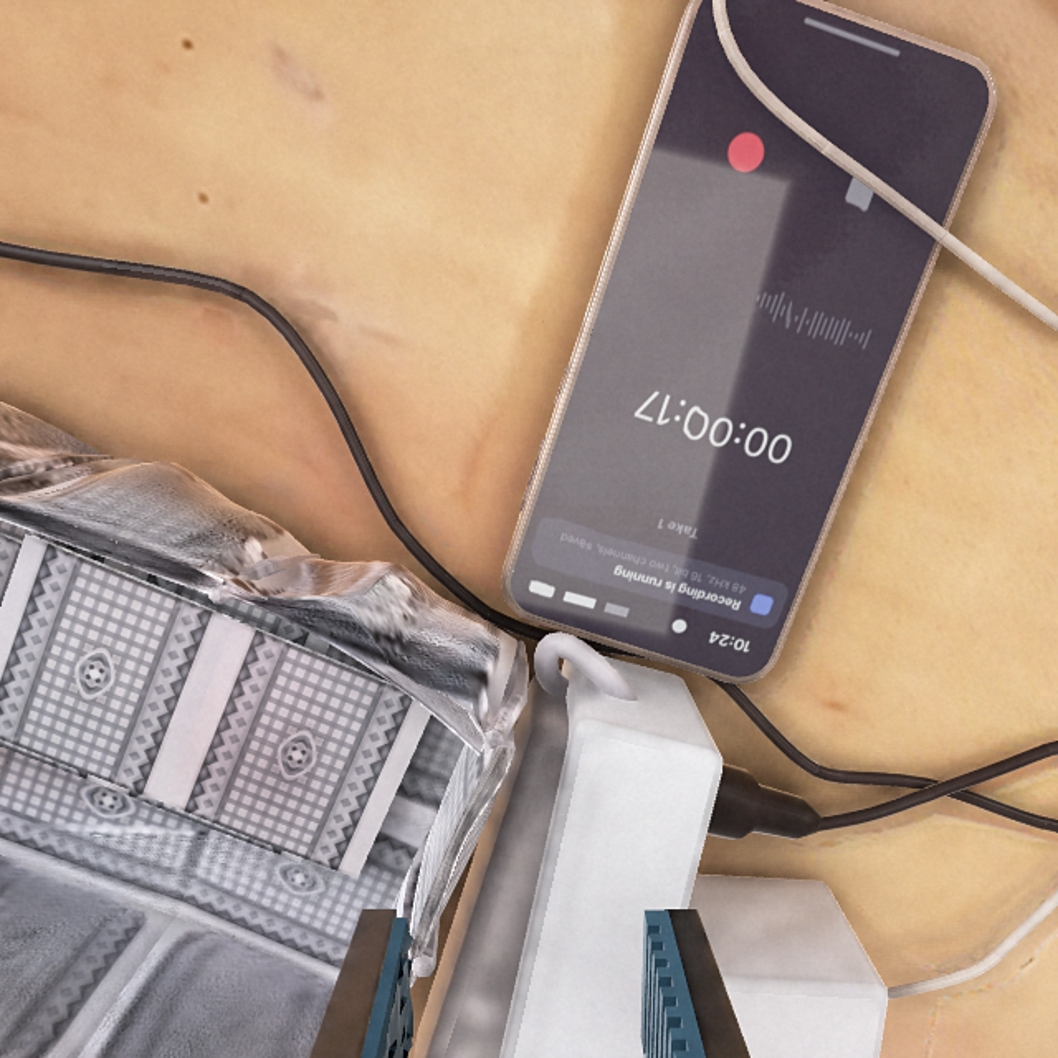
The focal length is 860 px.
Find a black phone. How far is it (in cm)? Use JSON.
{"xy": [721, 265], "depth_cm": 21.2}
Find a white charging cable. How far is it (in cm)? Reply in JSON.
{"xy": [1012, 291], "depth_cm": 21.3}
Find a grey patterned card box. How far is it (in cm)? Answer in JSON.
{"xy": [70, 642], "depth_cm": 22.6}
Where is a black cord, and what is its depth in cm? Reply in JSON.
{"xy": [779, 815], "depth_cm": 23.5}
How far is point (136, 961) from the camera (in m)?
0.23
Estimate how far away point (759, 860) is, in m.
0.25
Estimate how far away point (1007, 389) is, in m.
0.23
